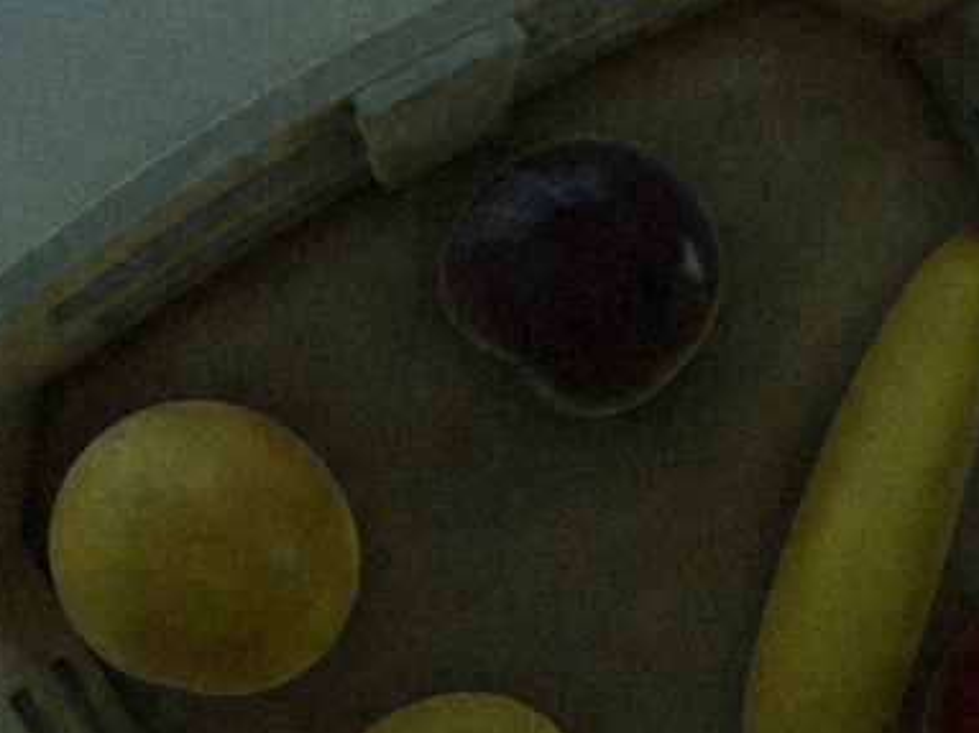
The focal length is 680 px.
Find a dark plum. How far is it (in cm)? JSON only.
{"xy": [573, 305], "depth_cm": 10.6}
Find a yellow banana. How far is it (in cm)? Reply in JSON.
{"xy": [918, 458], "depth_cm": 11.5}
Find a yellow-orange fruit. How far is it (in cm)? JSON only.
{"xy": [208, 512], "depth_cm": 10.0}
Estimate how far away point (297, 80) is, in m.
0.11
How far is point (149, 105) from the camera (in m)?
0.16
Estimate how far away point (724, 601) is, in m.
0.15
